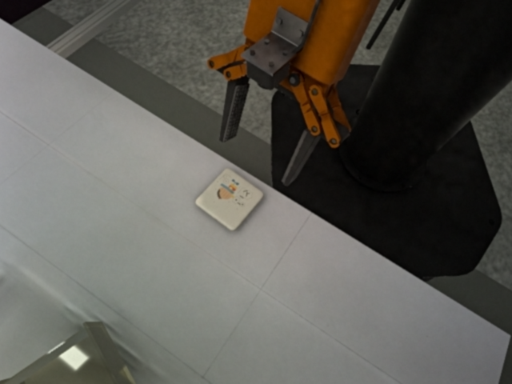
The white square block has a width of 5.7 cm.
